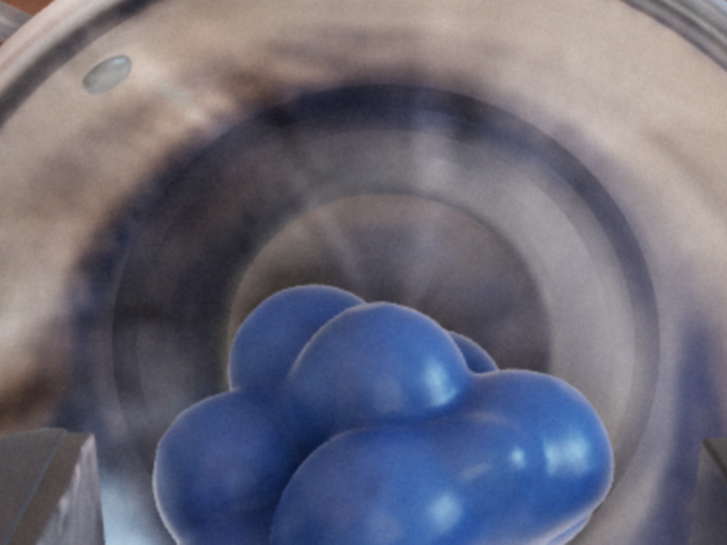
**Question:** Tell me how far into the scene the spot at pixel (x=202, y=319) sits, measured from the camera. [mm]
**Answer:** About 130 millimetres

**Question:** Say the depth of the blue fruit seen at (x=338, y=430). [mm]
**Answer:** About 102 millimetres

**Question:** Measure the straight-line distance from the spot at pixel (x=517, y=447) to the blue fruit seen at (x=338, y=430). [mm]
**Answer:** About 16 millimetres

